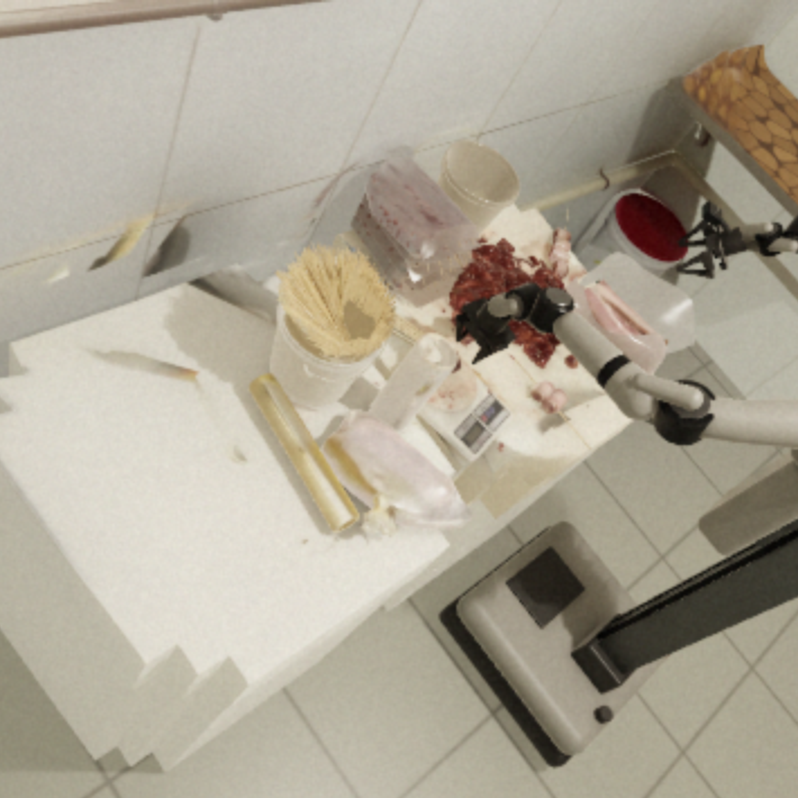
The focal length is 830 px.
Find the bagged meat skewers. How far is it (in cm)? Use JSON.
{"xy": [410, 212], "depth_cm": 165.4}
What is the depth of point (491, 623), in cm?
209.7
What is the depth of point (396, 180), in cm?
168.3
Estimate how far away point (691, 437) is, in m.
1.297
